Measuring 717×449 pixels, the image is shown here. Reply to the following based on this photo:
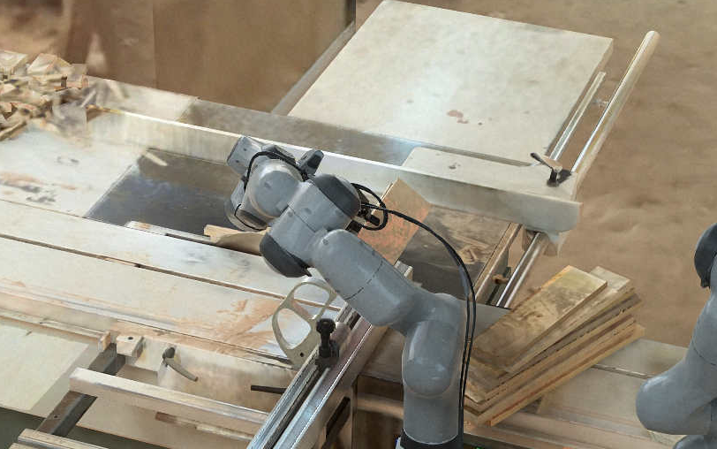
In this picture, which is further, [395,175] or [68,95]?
[68,95]

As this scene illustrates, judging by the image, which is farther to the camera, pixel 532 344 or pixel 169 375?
pixel 169 375

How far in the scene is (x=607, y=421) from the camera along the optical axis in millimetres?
4293

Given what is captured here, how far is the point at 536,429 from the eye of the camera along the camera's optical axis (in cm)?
432.9

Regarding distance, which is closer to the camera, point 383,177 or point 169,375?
point 169,375

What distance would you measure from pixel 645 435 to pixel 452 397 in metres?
0.53

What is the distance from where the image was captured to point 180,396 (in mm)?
4339

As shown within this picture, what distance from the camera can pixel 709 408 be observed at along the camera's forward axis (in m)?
3.73

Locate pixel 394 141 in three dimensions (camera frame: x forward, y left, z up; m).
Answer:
(5.288, -0.091, 0.210)

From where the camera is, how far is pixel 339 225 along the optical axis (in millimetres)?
3900

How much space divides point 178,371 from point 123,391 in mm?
158

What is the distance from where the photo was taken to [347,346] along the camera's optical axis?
4.38 metres

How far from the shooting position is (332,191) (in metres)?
3.88

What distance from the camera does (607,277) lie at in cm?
448.4

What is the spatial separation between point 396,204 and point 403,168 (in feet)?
1.54

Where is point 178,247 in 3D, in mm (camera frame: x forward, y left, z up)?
(4836, 418, -52)

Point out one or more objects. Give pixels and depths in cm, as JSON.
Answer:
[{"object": "wooden plank", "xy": [617, 289], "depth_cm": 444.5}, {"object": "yellow brown plank", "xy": [542, 306], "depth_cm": 435.4}]

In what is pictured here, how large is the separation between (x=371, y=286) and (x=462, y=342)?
21.7cm
